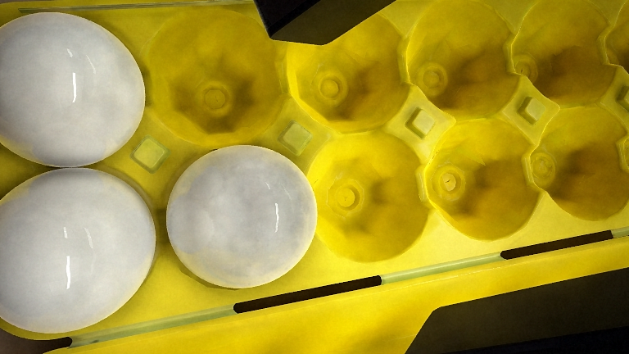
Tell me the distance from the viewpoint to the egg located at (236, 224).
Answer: The depth is 11.4 cm.
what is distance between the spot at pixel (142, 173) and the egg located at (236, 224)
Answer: I get 4.5 cm.
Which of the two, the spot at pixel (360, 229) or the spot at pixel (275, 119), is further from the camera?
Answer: Looks like the spot at pixel (360, 229).
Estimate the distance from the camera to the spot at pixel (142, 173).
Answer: Approximately 14.1 cm.
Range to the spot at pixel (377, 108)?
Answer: It's about 17.4 cm away.
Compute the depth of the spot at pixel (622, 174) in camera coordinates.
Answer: Estimated at 18.9 cm.
